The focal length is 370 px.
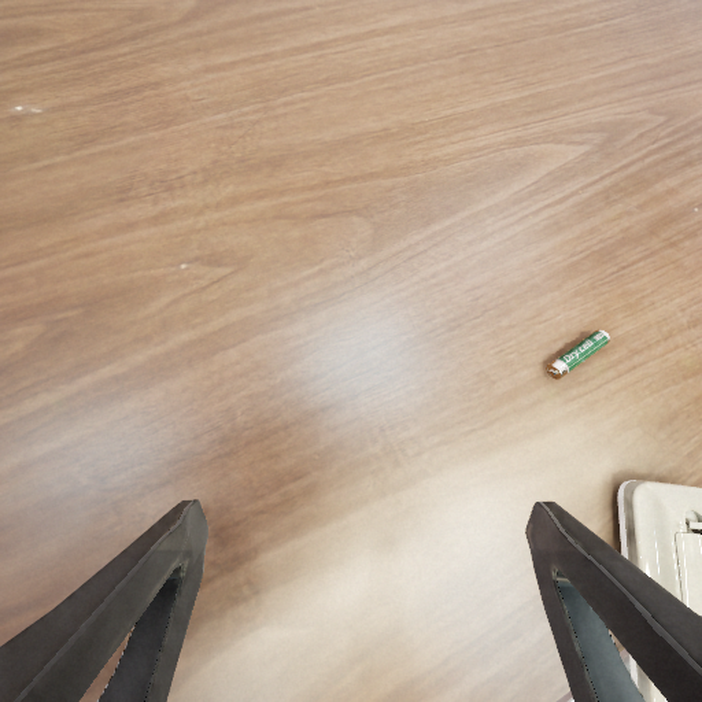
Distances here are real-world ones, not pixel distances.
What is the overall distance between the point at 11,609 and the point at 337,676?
146 mm

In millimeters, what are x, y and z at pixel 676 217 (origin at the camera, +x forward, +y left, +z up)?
(263, -234, 96)

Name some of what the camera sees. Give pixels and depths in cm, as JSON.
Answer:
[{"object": "green battery", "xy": [599, 340], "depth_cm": 21.7}]

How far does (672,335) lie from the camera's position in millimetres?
238

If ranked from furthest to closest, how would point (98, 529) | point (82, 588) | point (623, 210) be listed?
1. point (623, 210)
2. point (98, 529)
3. point (82, 588)

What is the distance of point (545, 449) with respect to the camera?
0.21 metres

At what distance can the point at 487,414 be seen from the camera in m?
0.21

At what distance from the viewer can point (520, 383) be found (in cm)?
21.5

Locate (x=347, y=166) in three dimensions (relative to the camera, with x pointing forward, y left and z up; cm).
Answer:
(23.6, 0.2, 11.9)

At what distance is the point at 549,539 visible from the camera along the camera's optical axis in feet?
0.28

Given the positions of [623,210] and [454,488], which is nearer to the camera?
[454,488]

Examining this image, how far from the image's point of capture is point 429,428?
0.661 ft

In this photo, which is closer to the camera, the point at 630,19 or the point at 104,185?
the point at 104,185

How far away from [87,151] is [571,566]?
293mm

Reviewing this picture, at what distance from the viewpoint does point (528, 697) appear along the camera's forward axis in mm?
176

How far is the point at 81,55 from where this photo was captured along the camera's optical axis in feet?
0.76

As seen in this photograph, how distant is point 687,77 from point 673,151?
0.08m

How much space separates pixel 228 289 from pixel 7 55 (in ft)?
0.67
